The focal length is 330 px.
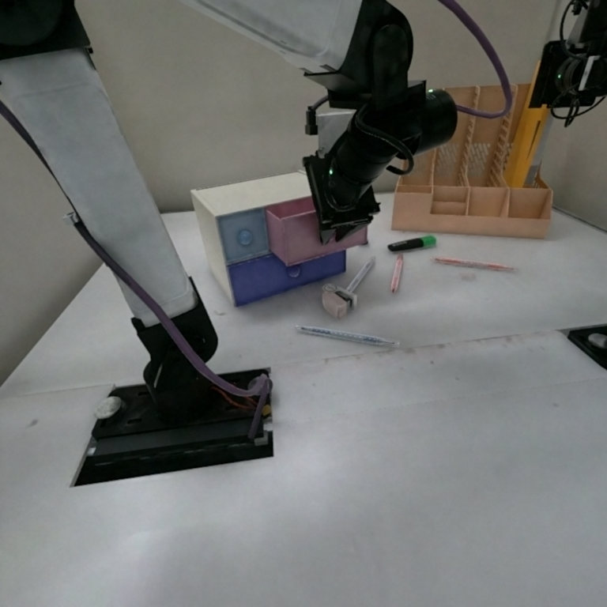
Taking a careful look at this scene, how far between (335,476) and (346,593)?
8.8 cm

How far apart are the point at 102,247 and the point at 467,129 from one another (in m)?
0.992

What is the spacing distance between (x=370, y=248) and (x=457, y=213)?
0.230m

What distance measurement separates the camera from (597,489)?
29.6 centimetres

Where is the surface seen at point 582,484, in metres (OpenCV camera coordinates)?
(0.253, 0.164, 0.301)

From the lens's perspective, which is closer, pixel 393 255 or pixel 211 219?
pixel 211 219

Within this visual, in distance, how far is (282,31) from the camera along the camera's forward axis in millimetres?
240

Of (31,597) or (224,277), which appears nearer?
(31,597)

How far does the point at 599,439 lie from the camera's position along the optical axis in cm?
33.4

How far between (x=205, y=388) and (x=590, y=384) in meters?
0.450

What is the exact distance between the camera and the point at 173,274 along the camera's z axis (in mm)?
288

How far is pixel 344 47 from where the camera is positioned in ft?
0.840

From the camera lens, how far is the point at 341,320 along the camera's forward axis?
0.526m

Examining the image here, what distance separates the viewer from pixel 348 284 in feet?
2.020

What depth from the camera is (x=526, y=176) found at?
0.726 meters

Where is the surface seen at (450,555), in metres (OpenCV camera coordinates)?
(0.116, 0.199, 0.263)

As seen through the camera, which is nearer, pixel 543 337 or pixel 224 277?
pixel 543 337
